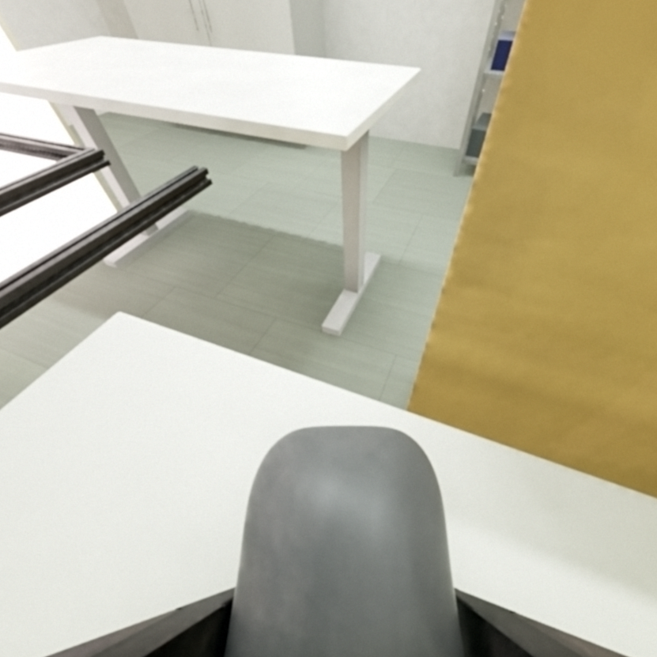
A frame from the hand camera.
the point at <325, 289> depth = 1369 millimeters
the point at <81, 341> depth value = 1261 millimeters
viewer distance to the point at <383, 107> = 753 millimeters
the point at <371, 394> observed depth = 1019 millimeters
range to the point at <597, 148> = 129 millimeters
